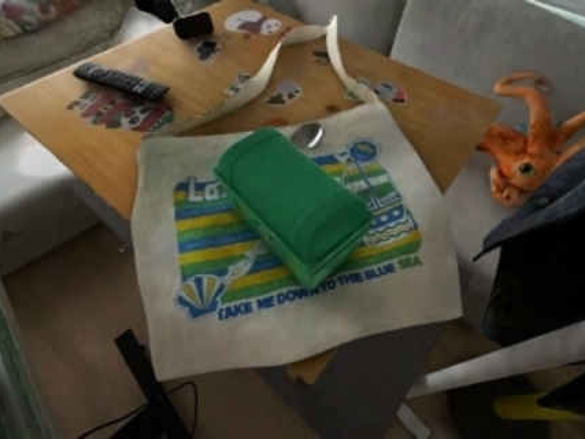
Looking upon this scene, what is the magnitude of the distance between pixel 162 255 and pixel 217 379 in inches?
38.10

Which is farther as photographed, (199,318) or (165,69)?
(165,69)

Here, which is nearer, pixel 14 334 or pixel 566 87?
pixel 14 334

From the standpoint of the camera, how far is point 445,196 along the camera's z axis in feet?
3.342

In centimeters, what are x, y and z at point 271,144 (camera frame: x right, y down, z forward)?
(-1.8, -6.5, 26.6)

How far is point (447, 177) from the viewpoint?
1.260 feet

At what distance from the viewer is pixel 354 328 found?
0.274 meters

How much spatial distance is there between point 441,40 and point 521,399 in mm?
1270

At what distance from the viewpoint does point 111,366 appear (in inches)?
44.78

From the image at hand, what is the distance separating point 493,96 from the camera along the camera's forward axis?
43.52 inches

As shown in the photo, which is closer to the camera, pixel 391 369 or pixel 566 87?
pixel 391 369

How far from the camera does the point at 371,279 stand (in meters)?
0.304

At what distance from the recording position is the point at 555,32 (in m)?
0.931

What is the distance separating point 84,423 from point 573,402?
1334 mm

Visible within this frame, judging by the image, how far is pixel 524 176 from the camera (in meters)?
0.909

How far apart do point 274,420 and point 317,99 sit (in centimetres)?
104.4

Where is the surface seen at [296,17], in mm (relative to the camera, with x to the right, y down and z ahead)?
(25, -1088, 1629)
